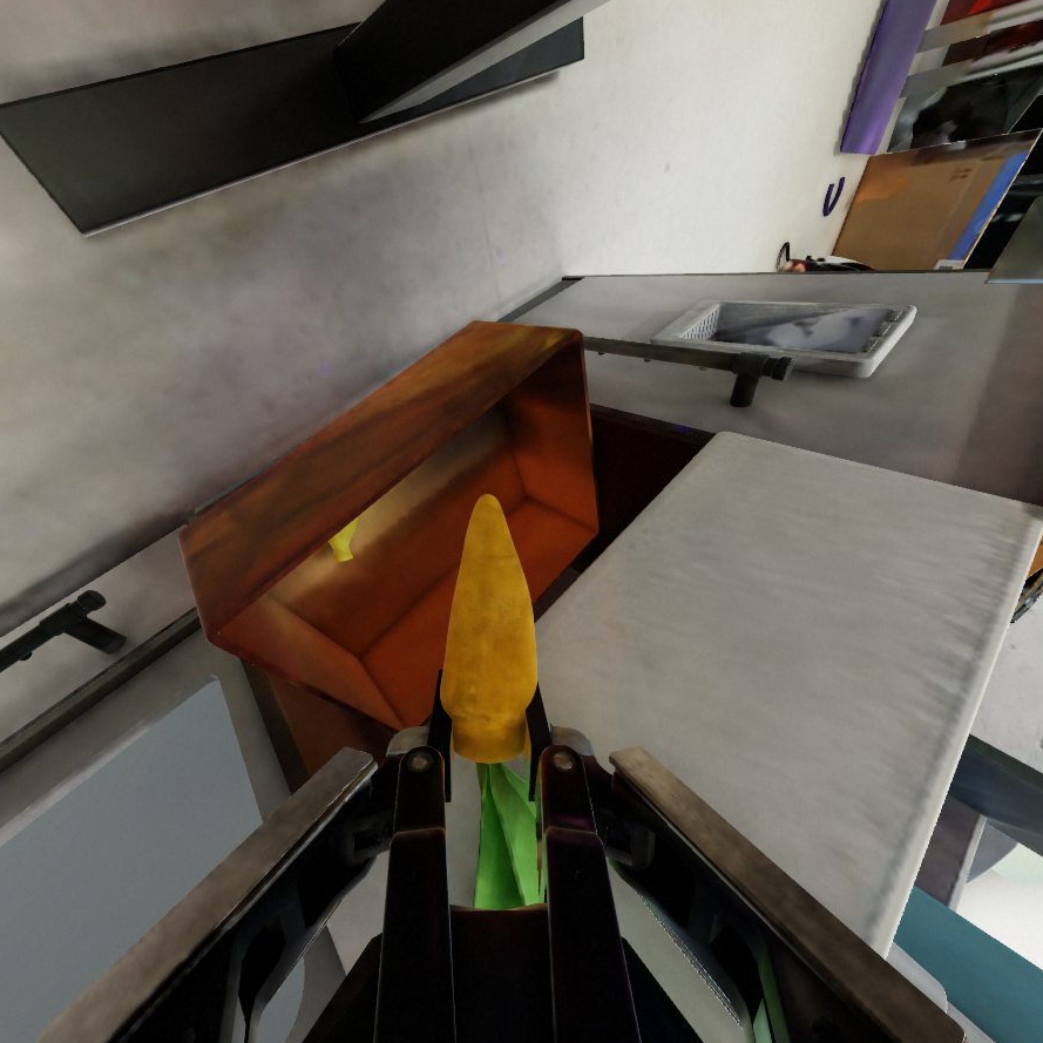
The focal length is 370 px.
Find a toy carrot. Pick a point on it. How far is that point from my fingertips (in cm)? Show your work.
Where the fingertips would meet: pixel (486, 692), depth ~ 14.7 cm
Toy carrot: pixel (492, 710), depth ~ 11.7 cm
Forward = object depth - fingertip depth = 11.7 - 14.7 = -3.0 cm
Right of the fingertips ~ 0.1 cm
Down from the fingertips ~ -0.6 cm
Total distance = sqrt(forward**2 + right**2 + down**2) = sqrt((-3.0)**2 + 0.1**2 + (-0.6)**2) = 3.1 cm
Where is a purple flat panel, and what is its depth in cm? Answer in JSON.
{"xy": [855, 136], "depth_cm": 113.6}
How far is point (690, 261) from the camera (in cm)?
88.6
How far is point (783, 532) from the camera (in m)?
0.203
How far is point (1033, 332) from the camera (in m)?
0.268
